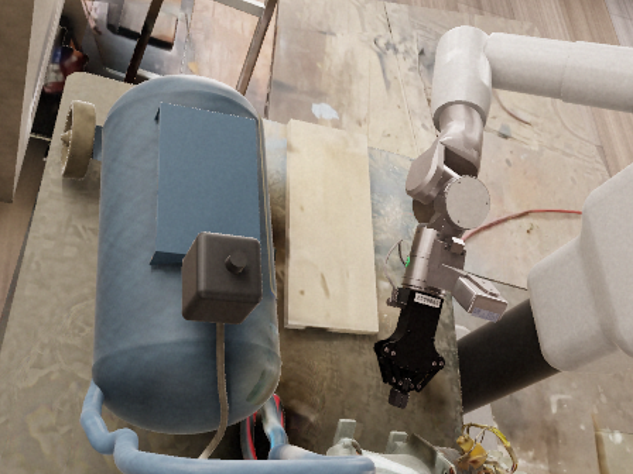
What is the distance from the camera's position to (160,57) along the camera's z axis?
2202mm

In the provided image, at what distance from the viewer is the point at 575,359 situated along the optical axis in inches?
41.97

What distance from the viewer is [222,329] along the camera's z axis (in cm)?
76.1

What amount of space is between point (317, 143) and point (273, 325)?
20.97 inches

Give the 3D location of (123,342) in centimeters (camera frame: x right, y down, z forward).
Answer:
(-20.7, 11.3, 78.1)

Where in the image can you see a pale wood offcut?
(336,161)

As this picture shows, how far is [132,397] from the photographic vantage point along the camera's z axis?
78.1 centimetres

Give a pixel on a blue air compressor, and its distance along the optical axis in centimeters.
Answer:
(209, 219), 82.3 centimeters

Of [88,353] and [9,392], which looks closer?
[9,392]

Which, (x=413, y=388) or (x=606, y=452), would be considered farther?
(x=606, y=452)

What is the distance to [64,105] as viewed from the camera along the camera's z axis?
1.16 meters

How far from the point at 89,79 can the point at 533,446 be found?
5.340 feet

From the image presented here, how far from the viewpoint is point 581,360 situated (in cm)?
106.3

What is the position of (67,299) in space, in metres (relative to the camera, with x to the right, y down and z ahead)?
(-0.352, 0.089, 1.024)

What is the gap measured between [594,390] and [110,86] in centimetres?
182.3

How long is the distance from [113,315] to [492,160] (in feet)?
6.63

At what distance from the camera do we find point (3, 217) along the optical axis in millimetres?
1775

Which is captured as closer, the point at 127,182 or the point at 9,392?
the point at 127,182

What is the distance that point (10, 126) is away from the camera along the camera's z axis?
1525 mm
